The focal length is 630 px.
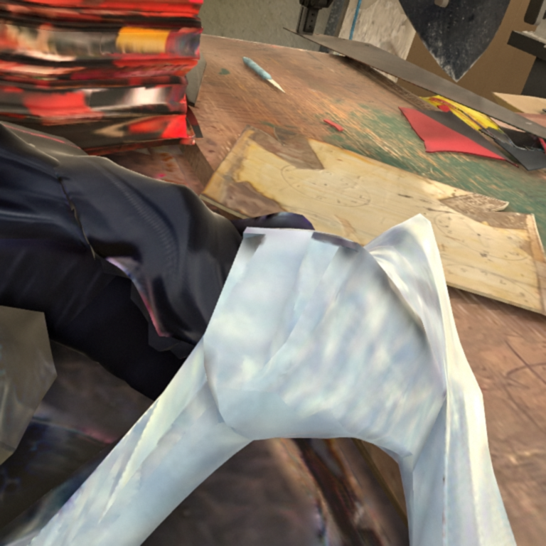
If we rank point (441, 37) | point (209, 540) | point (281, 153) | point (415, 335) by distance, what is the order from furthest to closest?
point (441, 37) > point (281, 153) > point (209, 540) > point (415, 335)

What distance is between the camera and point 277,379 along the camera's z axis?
0.392 ft

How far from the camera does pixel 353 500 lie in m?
0.24

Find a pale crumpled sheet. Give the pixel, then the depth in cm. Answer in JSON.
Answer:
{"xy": [278, 345], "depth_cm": 11.8}

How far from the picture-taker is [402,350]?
14.5 centimetres

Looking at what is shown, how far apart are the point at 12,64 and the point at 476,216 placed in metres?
0.31

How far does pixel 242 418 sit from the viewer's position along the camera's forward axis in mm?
124

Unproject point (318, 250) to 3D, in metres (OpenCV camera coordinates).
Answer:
(0.009, -0.004, 0.123)

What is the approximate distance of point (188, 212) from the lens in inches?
10.60

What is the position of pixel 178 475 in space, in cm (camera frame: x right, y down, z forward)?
(-2.2, 4.8, 14.9)

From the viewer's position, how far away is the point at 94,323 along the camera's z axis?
0.26 metres

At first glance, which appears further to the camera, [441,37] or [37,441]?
[441,37]

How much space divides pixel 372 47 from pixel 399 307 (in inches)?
33.71

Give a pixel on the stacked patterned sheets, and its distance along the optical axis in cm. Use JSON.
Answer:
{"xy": [45, 101], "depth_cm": 38.4}

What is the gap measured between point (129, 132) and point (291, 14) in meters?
1.21

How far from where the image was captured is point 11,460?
21.8cm

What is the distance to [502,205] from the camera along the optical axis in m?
0.47

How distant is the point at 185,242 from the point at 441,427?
0.437ft

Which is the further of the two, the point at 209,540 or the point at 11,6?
the point at 11,6
